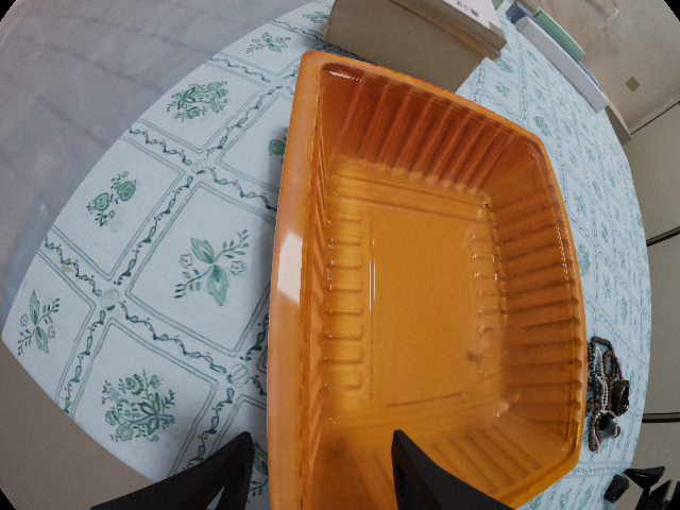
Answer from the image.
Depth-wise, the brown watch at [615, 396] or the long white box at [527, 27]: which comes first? the brown watch
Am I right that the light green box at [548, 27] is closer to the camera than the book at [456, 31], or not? no
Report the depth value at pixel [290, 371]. approx. 89 millimetres
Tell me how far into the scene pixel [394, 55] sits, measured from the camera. approx. 231 millimetres
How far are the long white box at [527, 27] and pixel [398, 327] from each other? approx. 845 millimetres
